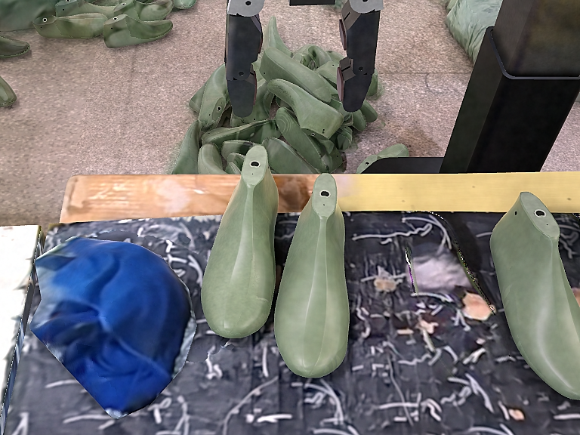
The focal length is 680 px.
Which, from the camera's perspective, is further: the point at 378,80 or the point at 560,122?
the point at 378,80

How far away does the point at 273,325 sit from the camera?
78.7 centimetres

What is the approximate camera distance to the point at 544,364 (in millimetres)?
739

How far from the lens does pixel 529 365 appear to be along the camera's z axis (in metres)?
0.76

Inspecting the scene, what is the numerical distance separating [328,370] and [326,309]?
6.9 cm

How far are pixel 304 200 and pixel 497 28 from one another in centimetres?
48.4

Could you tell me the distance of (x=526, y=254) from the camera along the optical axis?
2.580ft

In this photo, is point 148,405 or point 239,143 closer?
point 148,405

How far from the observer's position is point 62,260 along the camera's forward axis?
802 millimetres

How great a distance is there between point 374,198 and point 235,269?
0.26 m

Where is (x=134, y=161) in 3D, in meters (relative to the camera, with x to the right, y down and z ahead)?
(-0.460, -0.167, 2.003)

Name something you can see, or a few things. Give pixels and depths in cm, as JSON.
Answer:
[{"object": "blue cloth", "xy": [90, 292], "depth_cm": 73.9}]

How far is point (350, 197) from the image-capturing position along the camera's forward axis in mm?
939

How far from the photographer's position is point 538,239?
2.528 feet

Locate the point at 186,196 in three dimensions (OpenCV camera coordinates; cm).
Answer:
(-14.1, -2.8, 92.6)

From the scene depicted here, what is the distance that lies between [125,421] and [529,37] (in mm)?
796

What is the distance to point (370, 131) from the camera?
6.994 ft

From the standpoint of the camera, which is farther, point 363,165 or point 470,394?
point 363,165
